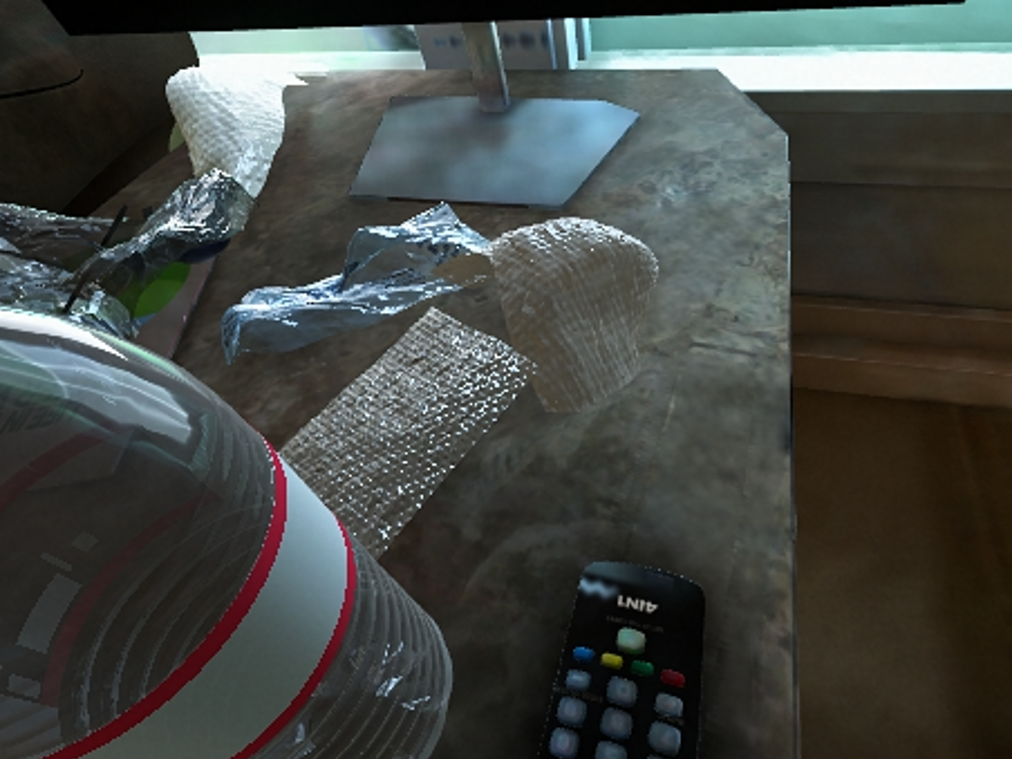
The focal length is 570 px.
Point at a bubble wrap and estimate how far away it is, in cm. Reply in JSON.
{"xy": [574, 310], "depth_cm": 26.1}
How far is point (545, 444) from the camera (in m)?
0.268
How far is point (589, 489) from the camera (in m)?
0.250
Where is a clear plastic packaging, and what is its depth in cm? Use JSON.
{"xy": [119, 278], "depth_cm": 26.2}
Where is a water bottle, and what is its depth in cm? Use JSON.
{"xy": [177, 598], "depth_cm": 8.4}
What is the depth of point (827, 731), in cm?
62.9
